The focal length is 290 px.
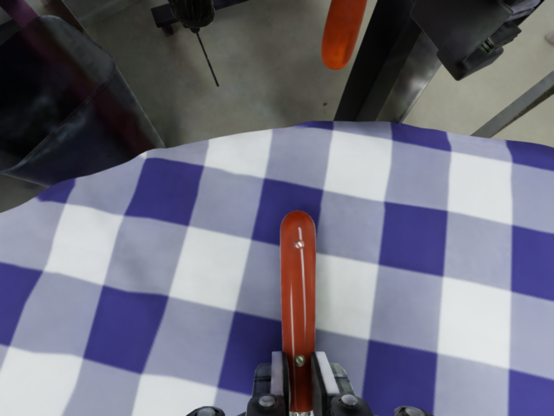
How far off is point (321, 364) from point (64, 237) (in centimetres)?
17.1

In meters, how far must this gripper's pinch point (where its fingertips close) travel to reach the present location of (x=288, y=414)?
0.037

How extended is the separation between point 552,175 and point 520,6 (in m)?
0.139

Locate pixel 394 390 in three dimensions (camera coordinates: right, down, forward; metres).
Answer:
(0.066, 0.103, 0.164)

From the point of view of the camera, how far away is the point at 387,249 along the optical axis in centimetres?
18.2

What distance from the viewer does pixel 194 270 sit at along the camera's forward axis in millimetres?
179

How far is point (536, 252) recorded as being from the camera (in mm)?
182

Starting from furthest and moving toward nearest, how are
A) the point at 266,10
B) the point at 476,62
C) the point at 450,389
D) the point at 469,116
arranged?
the point at 266,10, the point at 469,116, the point at 450,389, the point at 476,62

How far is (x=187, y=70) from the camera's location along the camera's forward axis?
1070 millimetres

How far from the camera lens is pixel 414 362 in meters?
0.167

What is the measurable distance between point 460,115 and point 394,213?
1.085m

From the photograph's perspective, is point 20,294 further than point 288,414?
Yes

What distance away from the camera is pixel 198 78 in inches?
41.84

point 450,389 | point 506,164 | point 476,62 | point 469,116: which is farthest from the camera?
point 469,116

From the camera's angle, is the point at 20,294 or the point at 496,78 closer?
the point at 20,294

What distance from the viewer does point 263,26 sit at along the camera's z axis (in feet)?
3.677

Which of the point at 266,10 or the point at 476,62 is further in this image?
the point at 266,10

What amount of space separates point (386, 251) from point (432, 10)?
0.416ft

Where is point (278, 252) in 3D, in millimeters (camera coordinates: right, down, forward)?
(1, 28, 181)

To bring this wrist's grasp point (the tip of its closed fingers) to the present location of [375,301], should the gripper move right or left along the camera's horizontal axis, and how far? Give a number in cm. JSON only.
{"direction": "right", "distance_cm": 4.9}

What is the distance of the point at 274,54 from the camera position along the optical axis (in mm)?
1090

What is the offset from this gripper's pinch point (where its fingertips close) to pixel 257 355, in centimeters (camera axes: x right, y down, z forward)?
(-2.1, 0.7, 3.1)

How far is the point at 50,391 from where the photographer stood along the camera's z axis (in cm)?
16.3

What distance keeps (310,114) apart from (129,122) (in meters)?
0.589

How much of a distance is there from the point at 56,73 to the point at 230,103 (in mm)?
498

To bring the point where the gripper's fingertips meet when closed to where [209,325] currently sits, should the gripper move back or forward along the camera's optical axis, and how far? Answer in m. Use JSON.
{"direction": "forward", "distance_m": 0.035}

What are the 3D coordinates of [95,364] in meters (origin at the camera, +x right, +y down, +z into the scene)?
(-0.104, 0.089, 0.166)
